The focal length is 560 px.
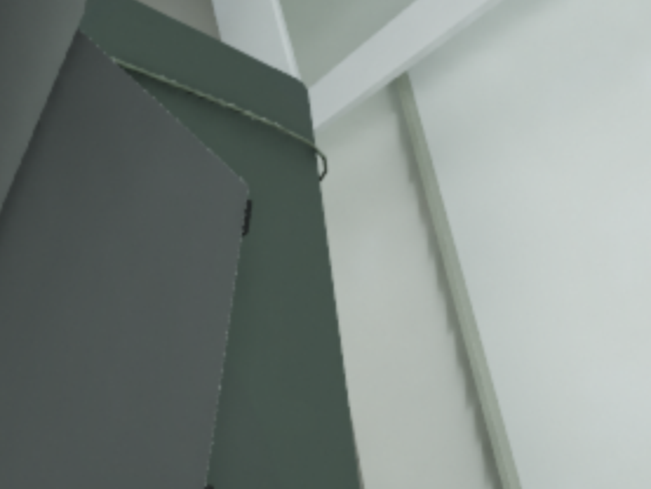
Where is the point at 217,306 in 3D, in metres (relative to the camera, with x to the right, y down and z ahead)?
(-0.098, 0.055, 0.482)

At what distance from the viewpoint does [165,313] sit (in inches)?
16.67

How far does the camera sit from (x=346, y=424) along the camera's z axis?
0.624 meters

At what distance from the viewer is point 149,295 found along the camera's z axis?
0.412 metres

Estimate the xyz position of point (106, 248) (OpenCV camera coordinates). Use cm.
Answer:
(-16.0, 0.3, 38.6)

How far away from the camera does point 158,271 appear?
42.7 centimetres

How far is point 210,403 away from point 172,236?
0.141 metres

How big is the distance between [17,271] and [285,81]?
1.773 ft

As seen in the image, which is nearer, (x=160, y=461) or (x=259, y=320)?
(x=160, y=461)

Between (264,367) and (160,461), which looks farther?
(264,367)

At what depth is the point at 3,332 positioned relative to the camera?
11.85 inches

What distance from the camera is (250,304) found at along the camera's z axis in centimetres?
58.8

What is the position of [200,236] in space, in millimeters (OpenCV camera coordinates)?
(-113, -7, 485)

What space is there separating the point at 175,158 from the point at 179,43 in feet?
0.818

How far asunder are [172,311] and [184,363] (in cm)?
4.2

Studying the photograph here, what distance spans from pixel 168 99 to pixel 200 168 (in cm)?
15.0

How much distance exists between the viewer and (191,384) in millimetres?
431

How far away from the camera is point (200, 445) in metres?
0.424

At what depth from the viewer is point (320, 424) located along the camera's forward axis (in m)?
0.597

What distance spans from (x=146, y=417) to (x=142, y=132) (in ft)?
0.747
